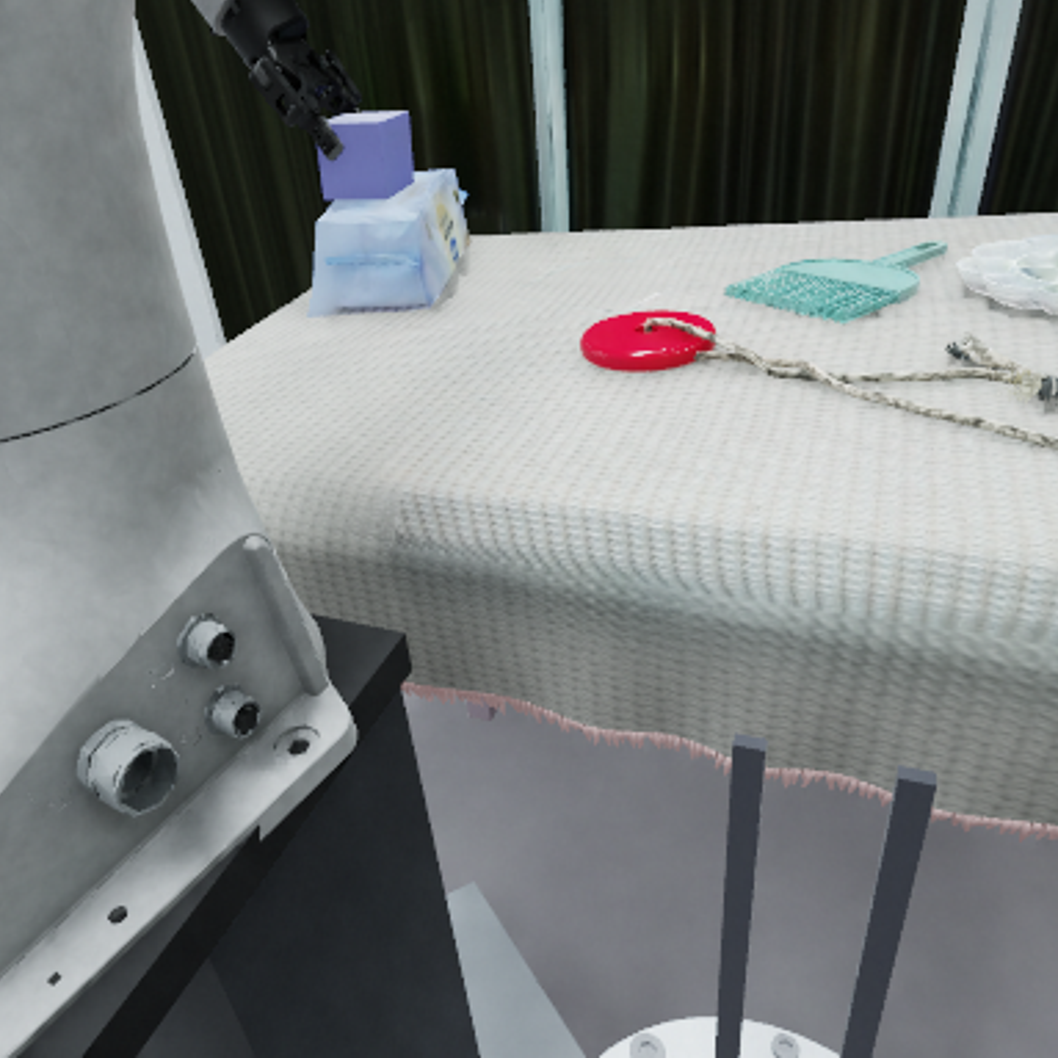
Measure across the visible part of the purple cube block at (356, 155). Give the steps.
Real span ≈ 9.6 cm
Edge pixels: (318, 158), (411, 153)
Apparent span = √((411 - 318)² + (158 - 153)²) = 93 px
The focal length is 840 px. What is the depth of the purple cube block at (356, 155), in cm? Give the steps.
Depth = focal length × real span / apparent span = 840 × 9.6 / 93 = 86.7 cm
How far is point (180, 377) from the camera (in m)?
0.264
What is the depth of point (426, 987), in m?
0.457
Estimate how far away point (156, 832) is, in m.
0.271
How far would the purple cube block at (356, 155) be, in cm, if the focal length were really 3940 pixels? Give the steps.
Depth = focal length × real span / apparent span = 3940 × 9.6 / 93 = 406.7 cm
